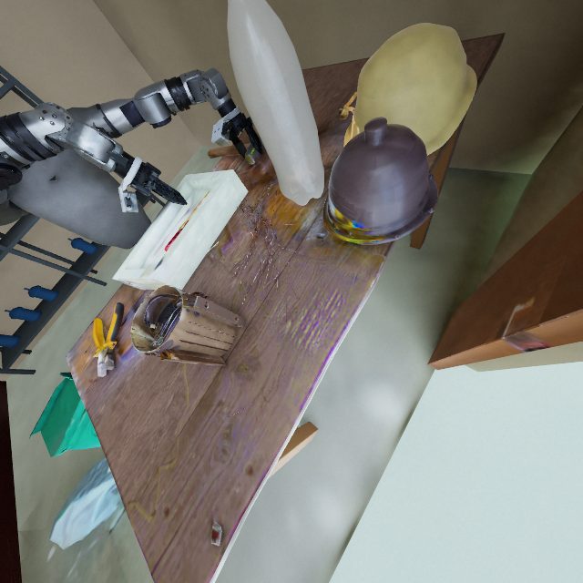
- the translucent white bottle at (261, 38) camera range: 0.260 m.
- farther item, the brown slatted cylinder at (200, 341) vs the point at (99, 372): The point at (99, 372).
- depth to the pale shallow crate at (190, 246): 0.523 m.
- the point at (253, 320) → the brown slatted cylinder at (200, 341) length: 0.111 m.
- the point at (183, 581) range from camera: 0.297 m.
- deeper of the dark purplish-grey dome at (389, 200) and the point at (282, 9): The point at (282, 9).
